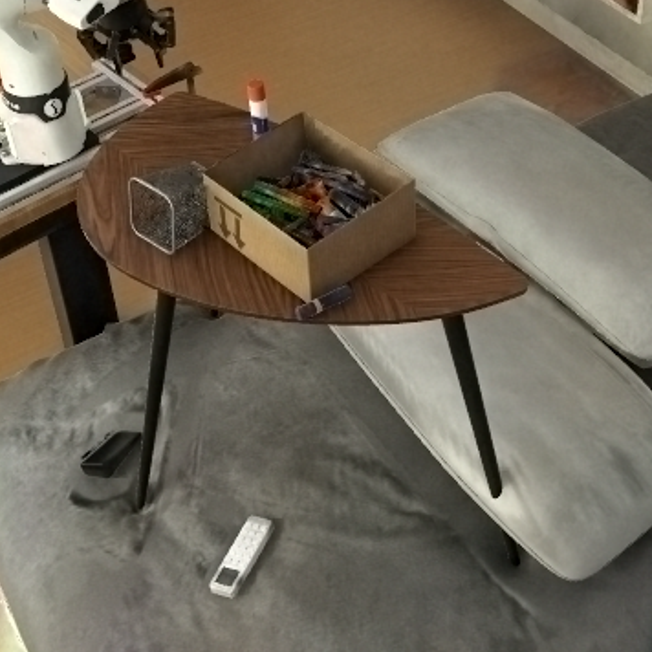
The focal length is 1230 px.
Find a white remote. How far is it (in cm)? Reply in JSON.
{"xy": [249, 541], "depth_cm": 192.1}
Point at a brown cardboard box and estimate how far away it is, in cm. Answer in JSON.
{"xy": [257, 235], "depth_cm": 168.0}
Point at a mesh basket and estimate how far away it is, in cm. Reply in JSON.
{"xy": [196, 176], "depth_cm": 177.8}
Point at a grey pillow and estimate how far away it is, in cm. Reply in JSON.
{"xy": [566, 185], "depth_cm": 216.3}
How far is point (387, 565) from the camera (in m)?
1.88
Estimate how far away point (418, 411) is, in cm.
198.0
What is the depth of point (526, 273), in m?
2.21
